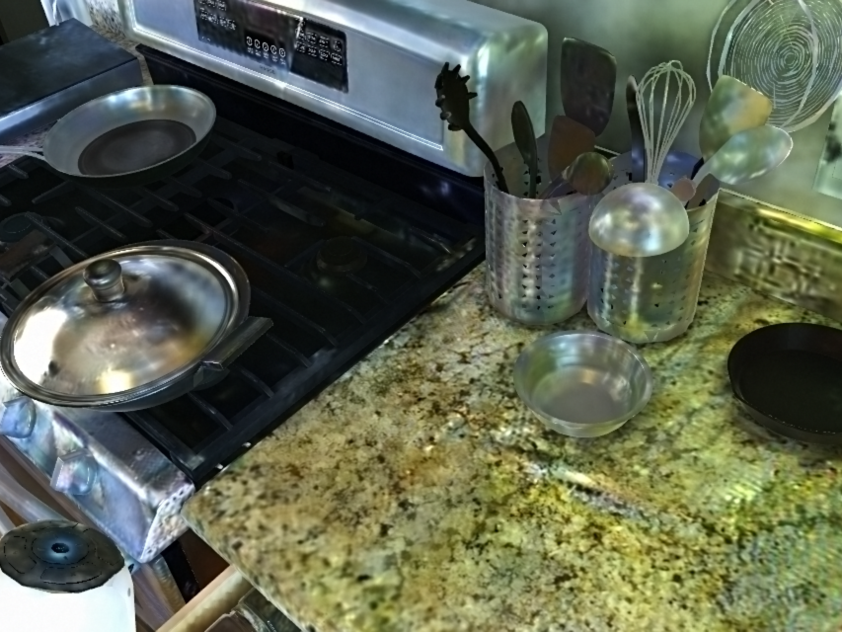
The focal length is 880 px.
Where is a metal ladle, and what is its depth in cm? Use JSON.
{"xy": [640, 207], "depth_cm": 77.9}
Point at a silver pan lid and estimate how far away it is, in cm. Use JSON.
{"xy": [146, 335], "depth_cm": 90.0}
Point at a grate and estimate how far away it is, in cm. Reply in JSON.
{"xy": [357, 333], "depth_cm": 101.5}
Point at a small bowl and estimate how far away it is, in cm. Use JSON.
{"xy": [610, 380], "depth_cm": 93.0}
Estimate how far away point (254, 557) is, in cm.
84.0
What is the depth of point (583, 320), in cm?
101.9
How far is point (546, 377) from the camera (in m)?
0.94
